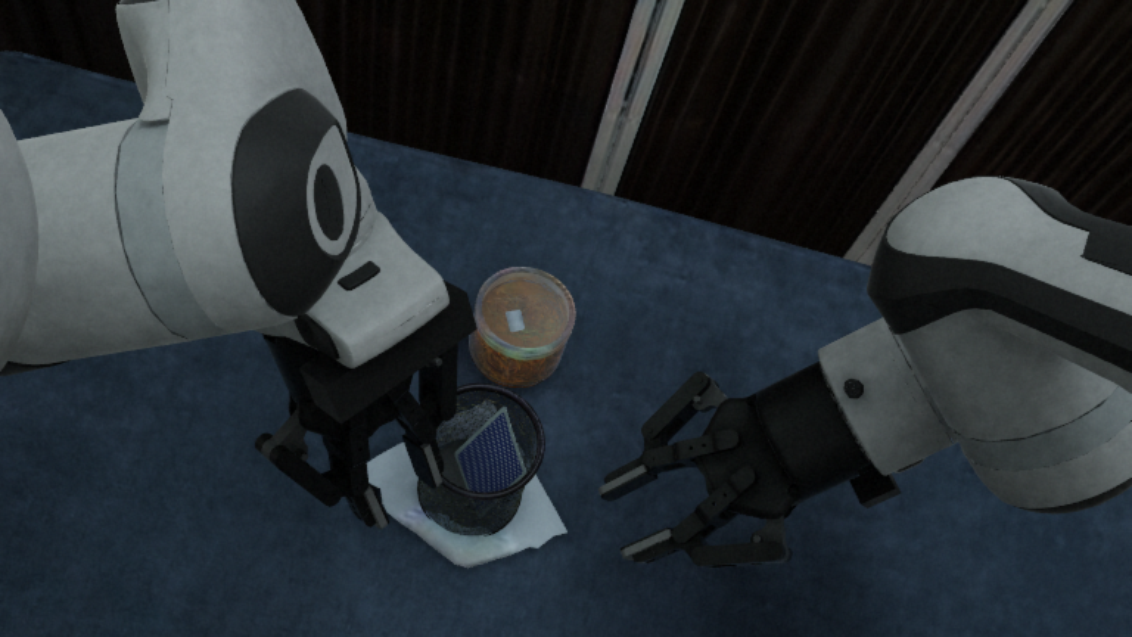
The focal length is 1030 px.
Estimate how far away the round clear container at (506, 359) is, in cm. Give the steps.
Real size ~ 7.3 cm
Edges: (470, 354), (557, 367)
Size in the image = sqrt((557 - 470)**2 + (367 - 354)**2) = 88 px
Distance from the camera = focal length * real size / size in the image = 1030 * 7.3 / 88 = 85.4 cm
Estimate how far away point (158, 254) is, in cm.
39.6
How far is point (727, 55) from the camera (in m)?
1.12
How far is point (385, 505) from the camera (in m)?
0.79
